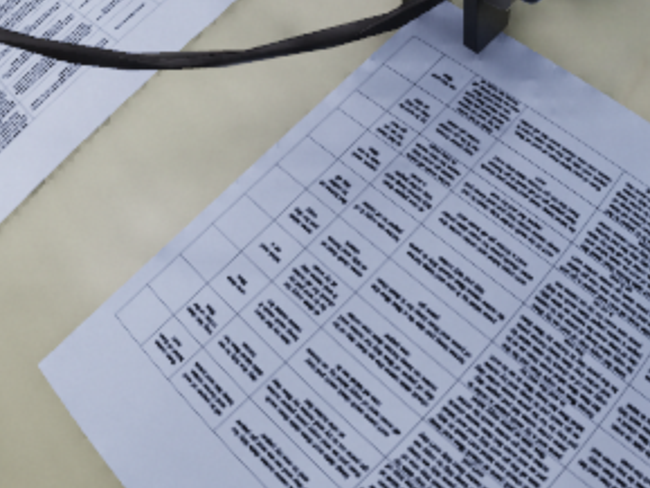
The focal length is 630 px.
The camera sees point [43, 349] at a depth of 8.5 in.
Point [358, 268] sits 8.2 in from the camera.
The distance from the camera to point [599, 149] is 8.2 in.
Of the two, point [534, 122] and point [190, 475], the farther is point [534, 122].
The Euclidean distance from point [383, 421] to point [43, 349] measures 4.9 in.
The distance from the camera to point [383, 421] comes out to 7.4 in.
